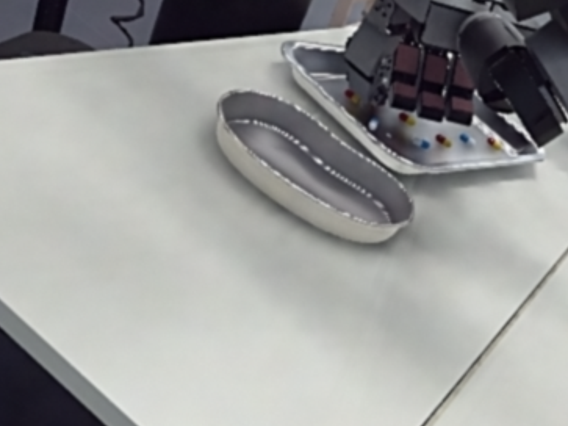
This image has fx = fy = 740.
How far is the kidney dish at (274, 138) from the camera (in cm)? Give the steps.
Real size ≈ 16.9 cm
Opposite edges: (217, 102), (394, 232)
Size in the image = √((394 − 217)² + (232 − 102)²) = 220 px
Depth = focal length × real size / size in the image = 740 × 16.9 / 220 = 56.8 cm
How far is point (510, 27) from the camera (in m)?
0.58
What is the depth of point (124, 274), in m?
0.41
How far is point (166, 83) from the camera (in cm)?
59.8
